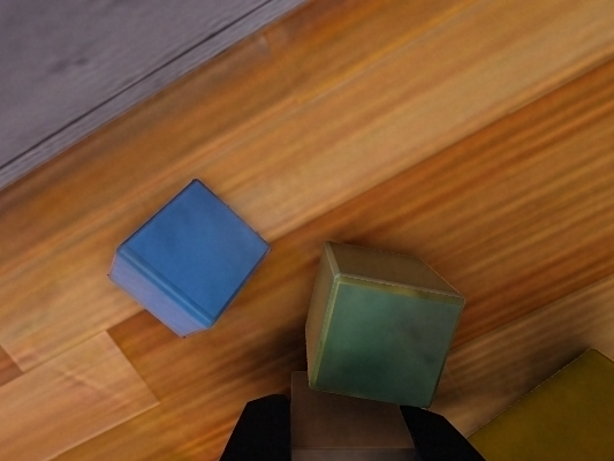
- distance camera to the green block at (391, 349) (centimeters): 8.0
- camera range to pixel (585, 265) (centimeters): 10.9
- the blue block at (199, 264) observed depth (centimeters): 9.0
- camera range to pixel (342, 236) (centimeters): 10.4
